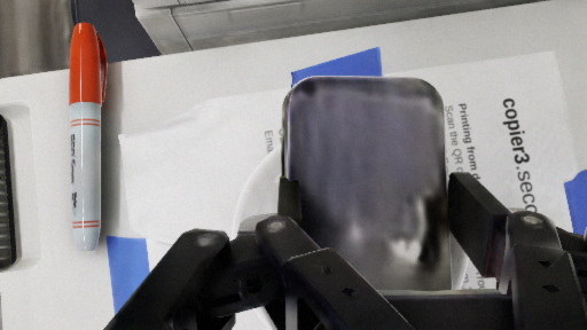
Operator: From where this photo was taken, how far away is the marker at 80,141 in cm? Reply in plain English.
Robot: The camera sees the marker at 80,141 at a depth of 26.2 centimeters.
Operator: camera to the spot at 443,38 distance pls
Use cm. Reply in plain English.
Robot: The z-distance from the camera to the spot at 443,38 is 29.2 centimeters.
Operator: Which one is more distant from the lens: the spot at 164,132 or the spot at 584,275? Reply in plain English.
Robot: Out of the spot at 164,132 and the spot at 584,275, the one further from the camera is the spot at 164,132.
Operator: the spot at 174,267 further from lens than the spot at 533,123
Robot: No.
